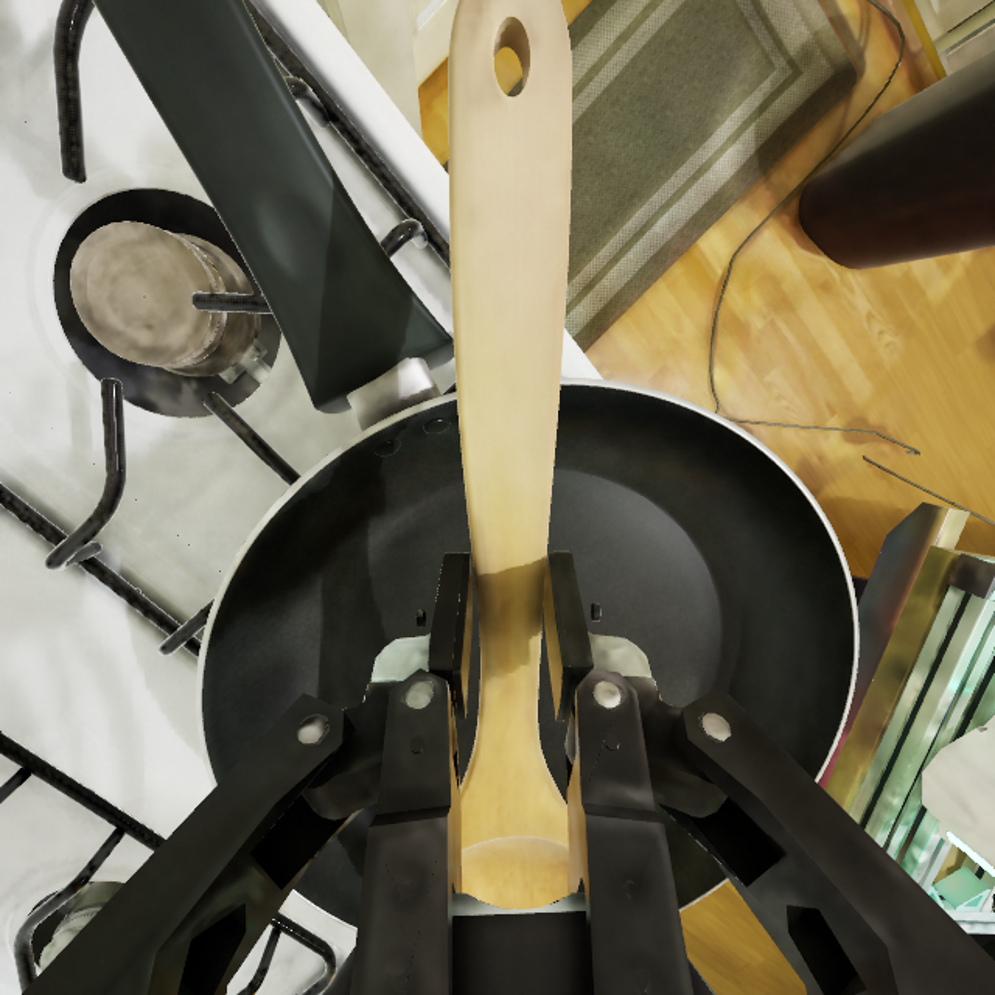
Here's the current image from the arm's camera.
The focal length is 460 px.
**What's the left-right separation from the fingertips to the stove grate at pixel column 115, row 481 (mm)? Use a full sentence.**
Measured sideways from the fingers, the position of the stove grate at pixel column 115, row 481 is 158 mm left.

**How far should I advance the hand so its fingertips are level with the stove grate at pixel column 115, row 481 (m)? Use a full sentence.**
Projected onto the approach axis, the distance from the fingertips to the stove grate at pixel column 115, row 481 comes to 0.062 m.

